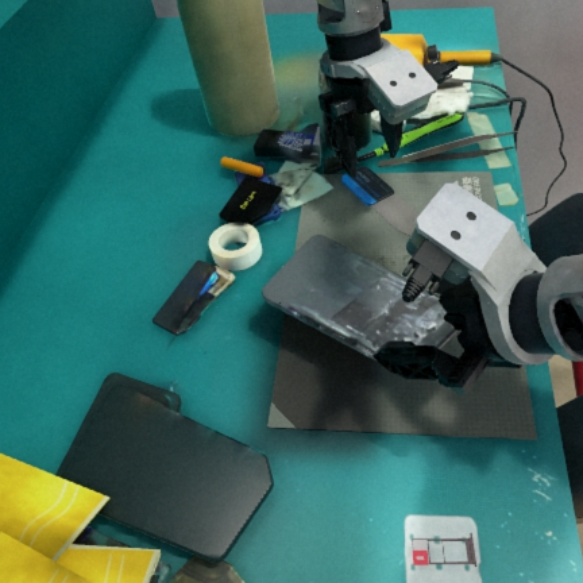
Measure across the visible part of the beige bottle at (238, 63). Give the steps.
Actual size: about 9.1 cm
Endpoints: (194, 71), (270, 59)
Size in the image = sqrt((270 - 194)^2 + (71 - 59)^2) = 77 px
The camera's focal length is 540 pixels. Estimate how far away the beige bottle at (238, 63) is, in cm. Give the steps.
Depth = focal length * actual size / size in the image = 540 * 9.1 / 77 = 63.8 cm
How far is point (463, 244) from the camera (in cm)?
31.0
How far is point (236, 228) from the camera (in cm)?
55.5
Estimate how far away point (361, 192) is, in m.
0.596
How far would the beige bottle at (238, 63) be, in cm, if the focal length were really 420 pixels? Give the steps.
Depth = focal length * actual size / size in the image = 420 * 9.1 / 77 = 49.6 cm
